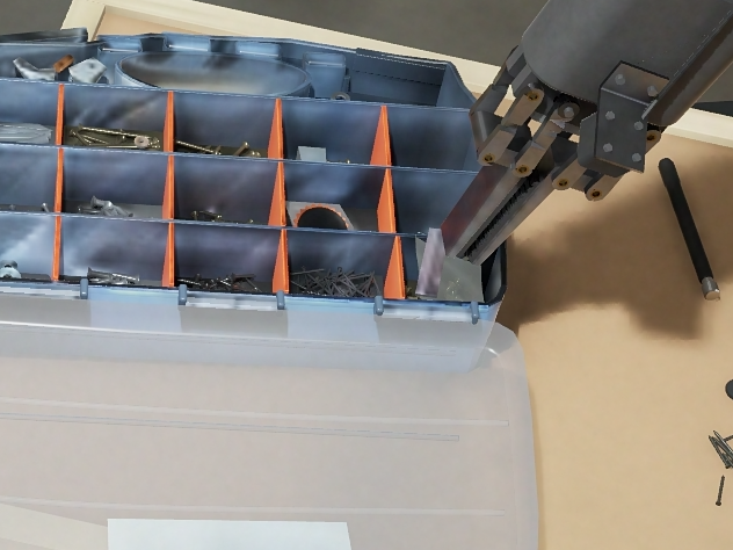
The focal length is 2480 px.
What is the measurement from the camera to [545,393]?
130.1 cm

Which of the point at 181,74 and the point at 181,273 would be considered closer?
the point at 181,273

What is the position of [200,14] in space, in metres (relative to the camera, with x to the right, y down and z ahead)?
(-0.098, -0.154, 1.460)

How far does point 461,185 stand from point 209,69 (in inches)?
6.74

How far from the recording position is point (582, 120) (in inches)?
45.09

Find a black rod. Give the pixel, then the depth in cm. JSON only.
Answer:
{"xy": [675, 192], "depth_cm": 140.3}

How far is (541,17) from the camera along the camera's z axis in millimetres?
1137

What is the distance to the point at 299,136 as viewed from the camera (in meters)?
1.365

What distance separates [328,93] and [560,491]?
0.963 ft

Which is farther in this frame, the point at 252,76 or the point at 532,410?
the point at 252,76

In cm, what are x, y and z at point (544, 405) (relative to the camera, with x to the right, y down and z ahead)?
(9.3, 6.8, 129.5)

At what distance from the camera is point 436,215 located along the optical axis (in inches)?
53.03

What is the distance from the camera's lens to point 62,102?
4.318ft

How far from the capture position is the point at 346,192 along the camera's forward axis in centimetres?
133.0

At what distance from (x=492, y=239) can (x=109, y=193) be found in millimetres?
222

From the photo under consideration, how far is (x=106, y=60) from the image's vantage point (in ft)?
4.561

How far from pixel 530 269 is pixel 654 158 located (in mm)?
123

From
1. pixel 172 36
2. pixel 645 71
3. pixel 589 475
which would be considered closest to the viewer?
pixel 645 71
